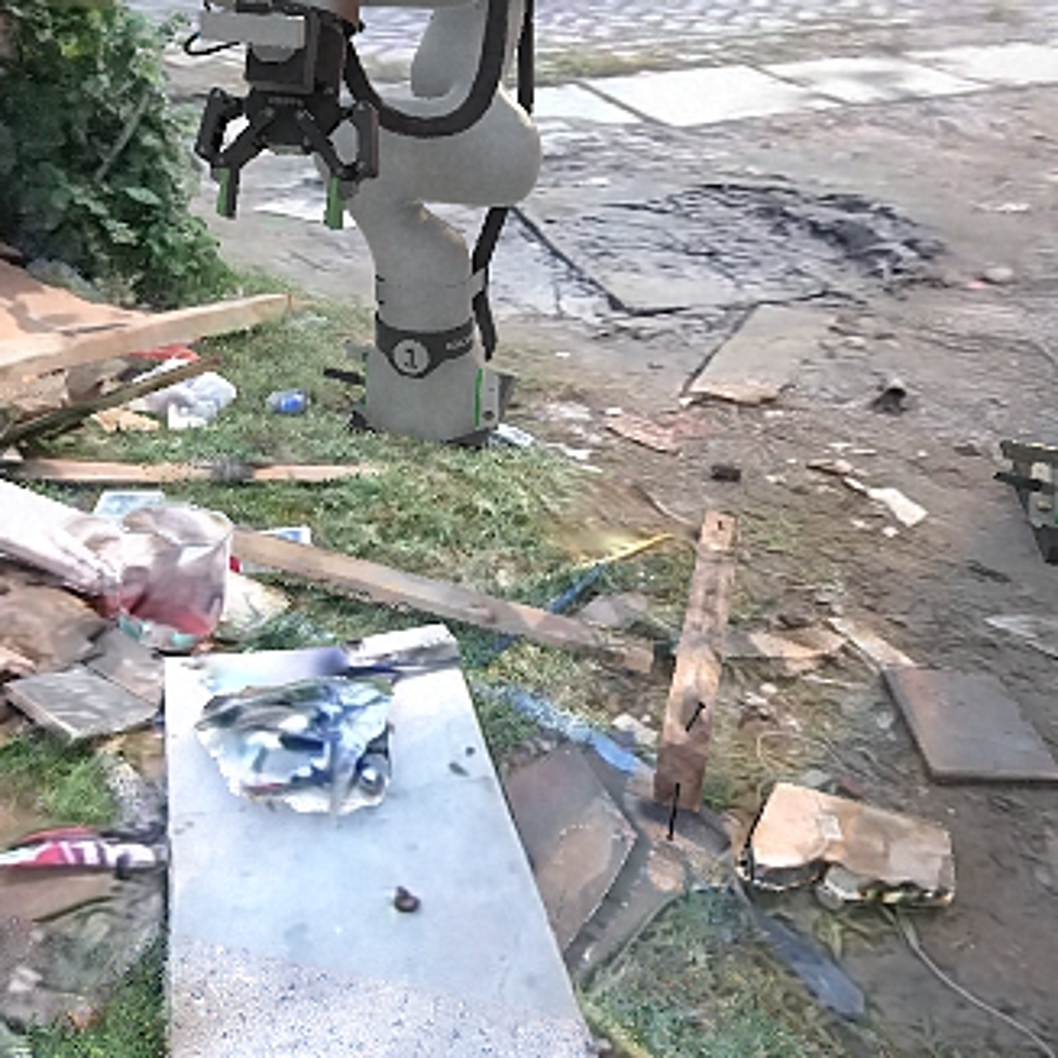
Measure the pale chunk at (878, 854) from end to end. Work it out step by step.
Real size ≈ 14.2 cm
Edges: (754, 830), (954, 870)
Size in pixels = √((954 − 754)² + (870 − 830)²) = 204 px
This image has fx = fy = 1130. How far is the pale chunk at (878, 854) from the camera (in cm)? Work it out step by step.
Distance = focal length × real size ÷ size in pixels = 1130 × 14.2 ÷ 204 = 78.7 cm
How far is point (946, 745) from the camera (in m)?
0.96
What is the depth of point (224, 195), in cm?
94.8
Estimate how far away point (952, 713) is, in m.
1.00
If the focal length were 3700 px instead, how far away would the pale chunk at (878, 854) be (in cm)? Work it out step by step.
Distance = focal length × real size ÷ size in pixels = 3700 × 14.2 ÷ 204 = 257.5 cm
